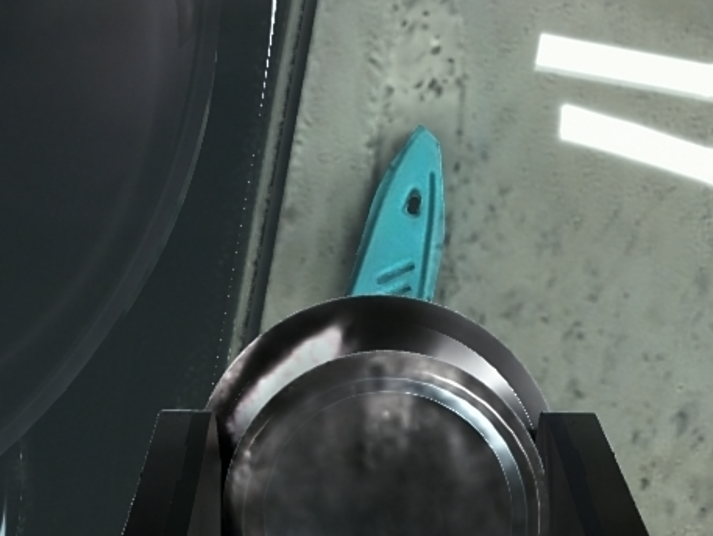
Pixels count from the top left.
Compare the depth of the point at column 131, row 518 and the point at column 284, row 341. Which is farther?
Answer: The point at column 284, row 341
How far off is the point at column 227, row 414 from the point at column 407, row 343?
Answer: About 1.1 in
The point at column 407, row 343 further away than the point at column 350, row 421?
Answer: Yep
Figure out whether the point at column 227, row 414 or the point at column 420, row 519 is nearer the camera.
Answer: The point at column 420, row 519
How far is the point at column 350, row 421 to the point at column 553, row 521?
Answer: About 1.2 in
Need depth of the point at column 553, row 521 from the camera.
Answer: About 4.0 in
